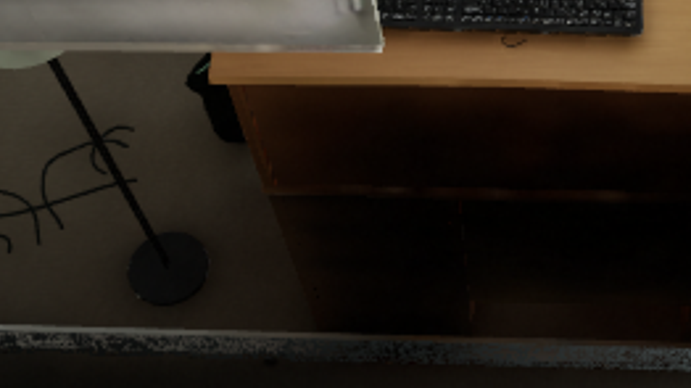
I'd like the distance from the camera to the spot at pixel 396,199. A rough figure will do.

2.4 metres.

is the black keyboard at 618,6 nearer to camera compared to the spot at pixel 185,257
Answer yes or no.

Yes.

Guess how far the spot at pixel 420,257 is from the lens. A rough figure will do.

2.7 metres.

